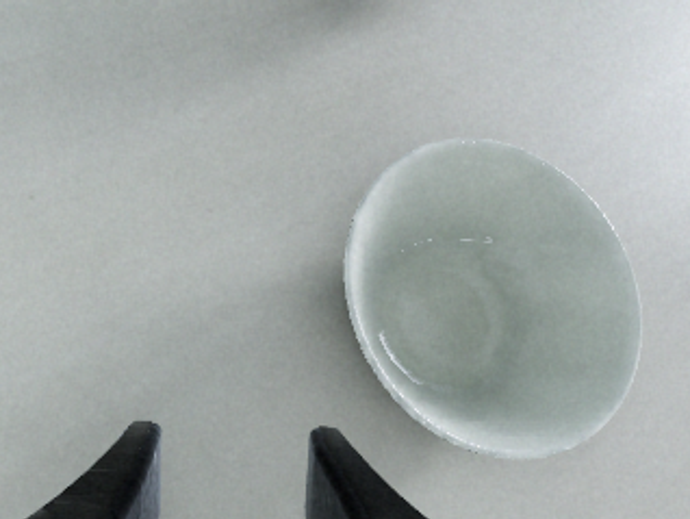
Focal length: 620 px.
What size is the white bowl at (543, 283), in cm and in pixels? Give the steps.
Actual span ≈ 13.2 cm
Opposite edges: (417, 148), (568, 449)
Apparent span = √((568 - 417)² + (449 - 148)²) = 337 px
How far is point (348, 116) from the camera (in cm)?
31.1
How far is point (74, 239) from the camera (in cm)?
26.0
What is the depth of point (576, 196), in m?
0.27
